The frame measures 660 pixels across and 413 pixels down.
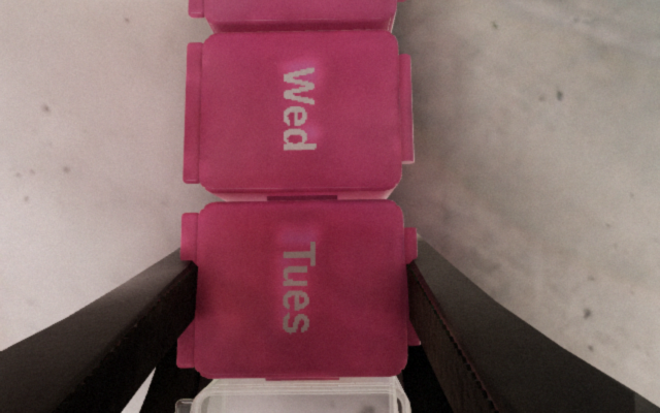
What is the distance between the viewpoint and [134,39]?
113mm

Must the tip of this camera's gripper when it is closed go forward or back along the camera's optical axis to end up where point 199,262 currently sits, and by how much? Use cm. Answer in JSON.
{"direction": "back", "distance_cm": 1.8}

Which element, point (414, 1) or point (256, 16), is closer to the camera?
point (256, 16)

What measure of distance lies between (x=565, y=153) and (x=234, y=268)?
8.3 centimetres

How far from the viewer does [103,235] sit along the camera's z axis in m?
0.110

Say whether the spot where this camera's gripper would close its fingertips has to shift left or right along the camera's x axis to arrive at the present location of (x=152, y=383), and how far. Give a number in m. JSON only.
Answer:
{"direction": "left", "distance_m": 0.025}

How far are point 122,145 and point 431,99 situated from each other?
0.261ft

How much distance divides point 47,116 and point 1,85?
0.63 inches

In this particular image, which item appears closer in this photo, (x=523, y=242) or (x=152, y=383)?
(x=152, y=383)

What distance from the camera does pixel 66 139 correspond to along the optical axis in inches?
4.42

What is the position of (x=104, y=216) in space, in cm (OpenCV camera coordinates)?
(-5.7, 0.2, 11.0)

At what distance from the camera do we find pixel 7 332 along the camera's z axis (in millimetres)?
109

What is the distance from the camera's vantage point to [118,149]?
0.111m

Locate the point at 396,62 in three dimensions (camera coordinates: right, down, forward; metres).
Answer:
(0.011, -0.024, 0.072)

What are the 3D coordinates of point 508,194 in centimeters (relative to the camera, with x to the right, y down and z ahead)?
(4.3, -0.3, 10.4)

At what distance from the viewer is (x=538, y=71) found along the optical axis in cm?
10.6

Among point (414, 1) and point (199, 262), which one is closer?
point (199, 262)

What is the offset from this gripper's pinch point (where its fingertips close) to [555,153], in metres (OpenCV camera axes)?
(0.059, -0.023, 0.018)

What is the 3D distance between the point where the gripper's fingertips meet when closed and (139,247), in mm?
49

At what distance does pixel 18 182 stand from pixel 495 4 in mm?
130

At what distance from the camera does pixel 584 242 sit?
0.102 metres

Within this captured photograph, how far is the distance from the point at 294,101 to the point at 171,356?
0.156 feet

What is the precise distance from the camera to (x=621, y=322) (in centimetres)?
10.0

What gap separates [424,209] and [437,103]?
26 millimetres

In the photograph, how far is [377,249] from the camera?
68 millimetres
